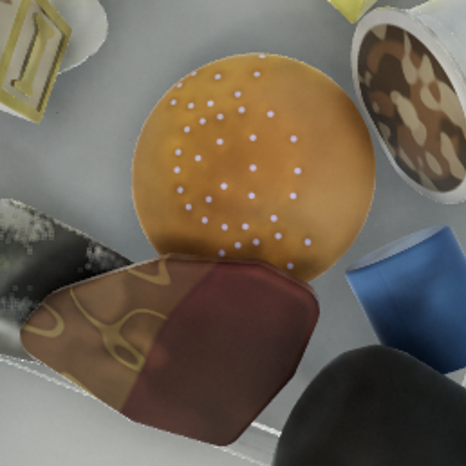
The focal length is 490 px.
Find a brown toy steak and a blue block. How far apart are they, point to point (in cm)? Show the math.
Brown toy steak: at (192, 311), depth ≈ 13.3 cm
Blue block: at (425, 297), depth ≈ 11.6 cm
Offset across the image ≈ 5.5 cm
Depth offset = 13.3 − 11.6 = 1.7 cm
Distance = √(offset across the image² + depth offset²) = √(5.5² + 1.7²) = 5.8 cm
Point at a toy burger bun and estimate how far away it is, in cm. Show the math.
Position in the image: (253, 188)
Opposite edges: (137, 140), (375, 184)
Apparent size = √((375 − 137)² + (184 − 140)²) = 242 px
Real size ≈ 6.7 cm
Distance from the camera = focal length × real size / apparent size = 490 × 6.7 / 242 = 13.6 cm
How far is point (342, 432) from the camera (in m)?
0.104
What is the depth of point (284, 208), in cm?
13.0
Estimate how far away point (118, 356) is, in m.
0.142
